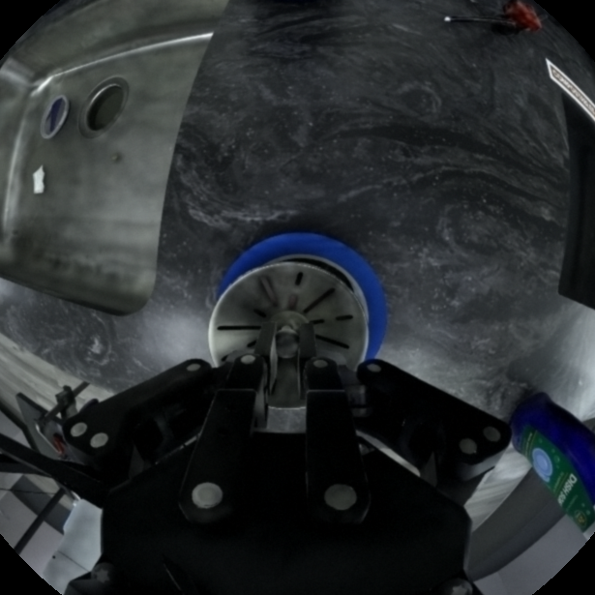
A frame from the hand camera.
Tell which is farther away: the cup lid at pixel x=50, y=132 or the point at x=344, y=201.
Answer: the cup lid at pixel x=50, y=132
Say the depth of the point at x=518, y=128.
Answer: 13.7 centimetres
What's the spatial distance between the point at x=63, y=230 and the cup lid at pixel x=50, y=132?
Answer: 21.1 centimetres
Compute the depth of the point at x=45, y=452 in camera coordinates.
Answer: 36.9 centimetres
Which is closer to where the photo was taken from, the point at x=469, y=293 or the point at x=63, y=230?
Answer: the point at x=469, y=293
In the actual world, the point at x=103, y=192 is how far from the point at x=469, y=293?
Answer: 47.5 centimetres
